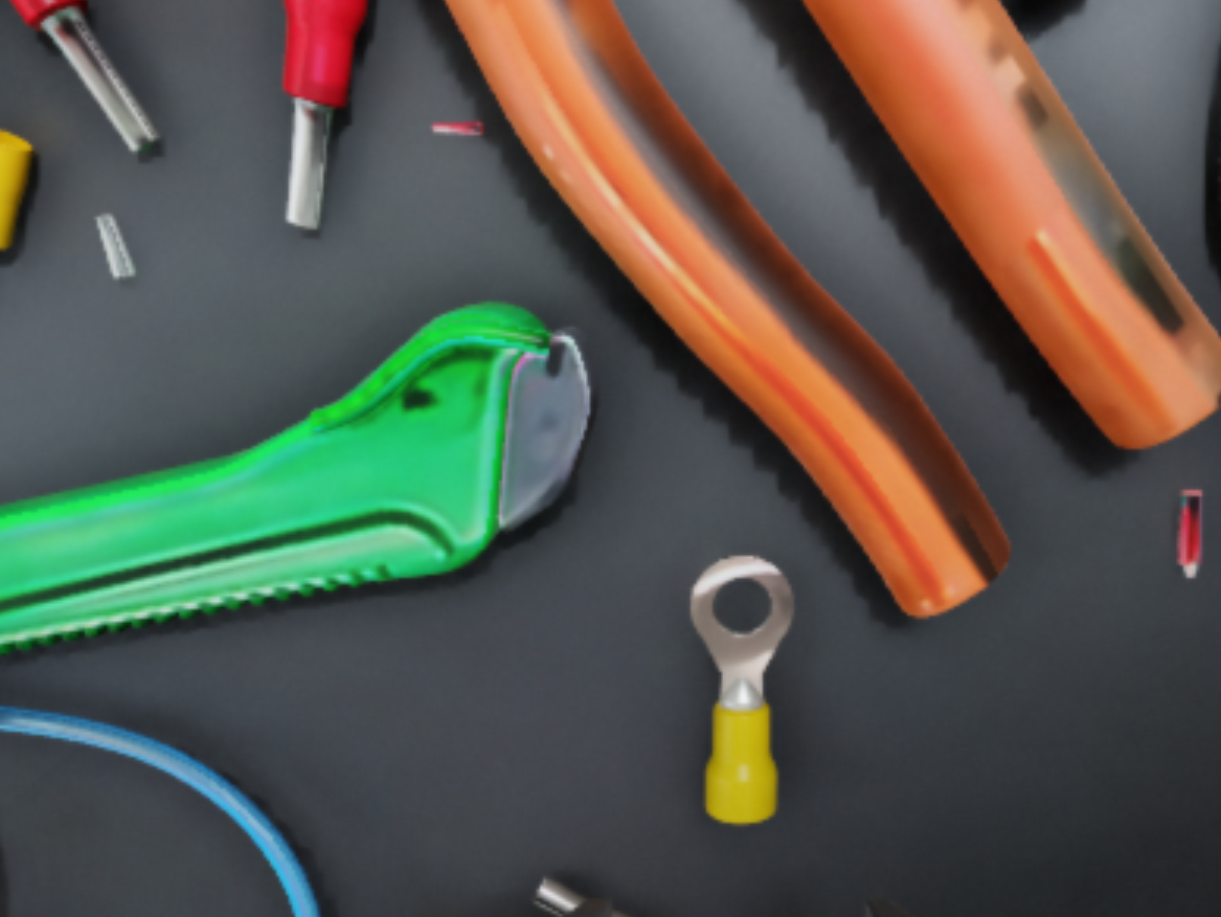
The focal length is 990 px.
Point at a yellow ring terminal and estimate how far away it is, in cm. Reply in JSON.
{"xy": [745, 786], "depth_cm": 16.4}
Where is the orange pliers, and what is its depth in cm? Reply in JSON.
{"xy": [883, 450], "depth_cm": 13.6}
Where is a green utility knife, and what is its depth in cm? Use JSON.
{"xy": [359, 494], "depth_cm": 14.6}
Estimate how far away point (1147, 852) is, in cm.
18.3
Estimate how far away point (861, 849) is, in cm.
18.4
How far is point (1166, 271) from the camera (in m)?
0.13
